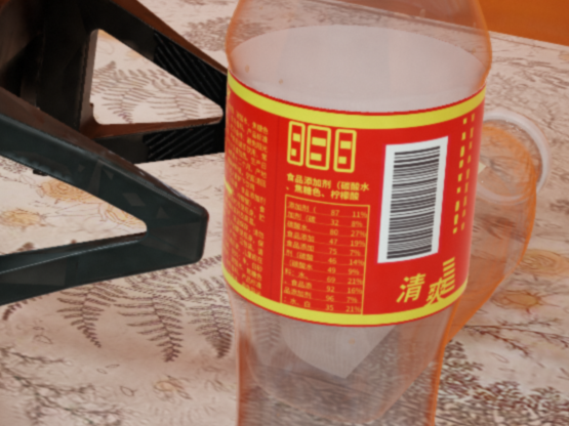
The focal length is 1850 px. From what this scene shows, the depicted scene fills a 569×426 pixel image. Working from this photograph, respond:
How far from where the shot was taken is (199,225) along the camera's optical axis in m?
0.473

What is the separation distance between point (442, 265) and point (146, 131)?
115 mm

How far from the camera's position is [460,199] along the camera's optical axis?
501 millimetres

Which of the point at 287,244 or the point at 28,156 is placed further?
the point at 287,244

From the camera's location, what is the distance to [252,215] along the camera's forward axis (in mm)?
500

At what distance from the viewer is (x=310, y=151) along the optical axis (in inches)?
18.94

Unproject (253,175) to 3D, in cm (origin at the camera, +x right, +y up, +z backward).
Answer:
(-0.8, 1.0, -49.5)

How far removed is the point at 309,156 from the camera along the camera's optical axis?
0.482 meters

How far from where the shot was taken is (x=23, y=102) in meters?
0.469

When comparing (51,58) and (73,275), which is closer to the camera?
(73,275)

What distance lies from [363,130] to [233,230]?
55 mm

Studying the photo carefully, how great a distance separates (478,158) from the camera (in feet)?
1.665

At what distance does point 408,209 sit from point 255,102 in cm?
4.9

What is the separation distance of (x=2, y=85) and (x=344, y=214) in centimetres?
12.6

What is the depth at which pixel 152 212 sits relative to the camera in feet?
1.546

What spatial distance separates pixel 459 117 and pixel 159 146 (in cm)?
11.8

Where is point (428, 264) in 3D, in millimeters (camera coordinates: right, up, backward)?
(39, -14, -499)

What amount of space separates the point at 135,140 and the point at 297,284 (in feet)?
0.321

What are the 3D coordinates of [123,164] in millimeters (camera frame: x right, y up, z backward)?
(-41, 12, -470)

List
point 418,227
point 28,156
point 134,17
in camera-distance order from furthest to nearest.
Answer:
point 134,17, point 418,227, point 28,156

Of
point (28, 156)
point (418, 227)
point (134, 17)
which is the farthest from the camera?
point (134, 17)

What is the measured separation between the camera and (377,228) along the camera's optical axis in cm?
48.8
